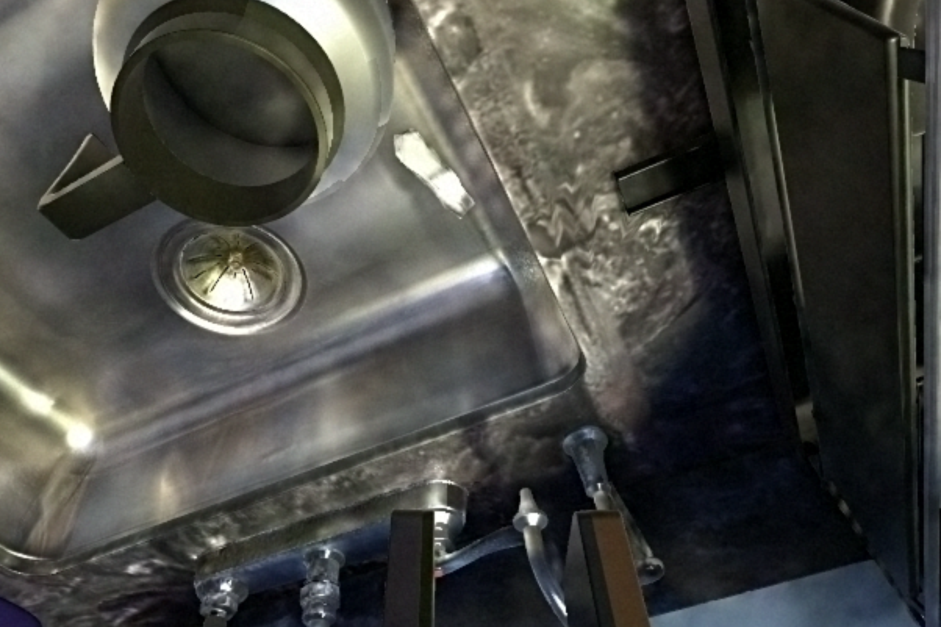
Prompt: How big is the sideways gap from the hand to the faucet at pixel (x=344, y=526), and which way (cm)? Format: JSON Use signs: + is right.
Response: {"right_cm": -8.6}

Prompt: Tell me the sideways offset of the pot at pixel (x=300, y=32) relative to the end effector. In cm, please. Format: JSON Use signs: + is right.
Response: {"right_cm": -7.7}

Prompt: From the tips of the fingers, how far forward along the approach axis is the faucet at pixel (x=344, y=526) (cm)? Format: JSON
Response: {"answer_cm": 25.8}

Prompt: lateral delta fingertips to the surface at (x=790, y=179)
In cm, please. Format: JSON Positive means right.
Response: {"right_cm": 13.1}

